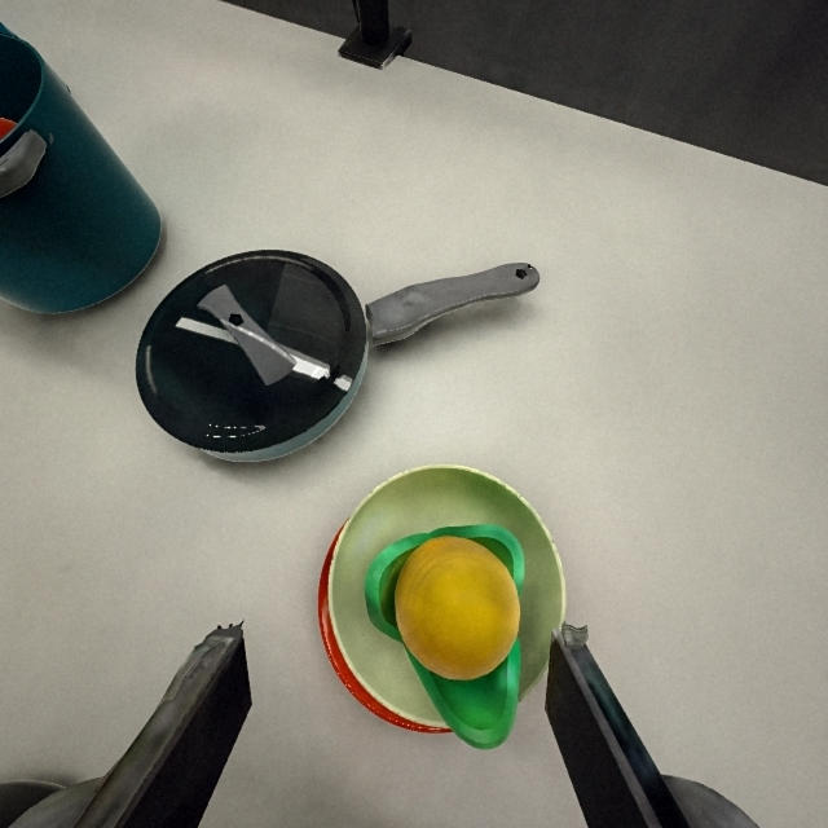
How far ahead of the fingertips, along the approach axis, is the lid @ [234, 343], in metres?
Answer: around 0.084 metres
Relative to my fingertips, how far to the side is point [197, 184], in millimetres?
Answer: left 153 millimetres
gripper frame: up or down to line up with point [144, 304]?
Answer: up
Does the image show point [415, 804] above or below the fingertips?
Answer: below
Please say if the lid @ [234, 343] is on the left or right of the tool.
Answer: left
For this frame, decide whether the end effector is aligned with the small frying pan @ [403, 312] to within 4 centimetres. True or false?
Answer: false
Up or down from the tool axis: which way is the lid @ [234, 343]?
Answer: up
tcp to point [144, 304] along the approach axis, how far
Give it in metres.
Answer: around 0.144 metres
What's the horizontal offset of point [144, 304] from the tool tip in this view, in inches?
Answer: left 6.5 inches
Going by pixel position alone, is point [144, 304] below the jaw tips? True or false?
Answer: false
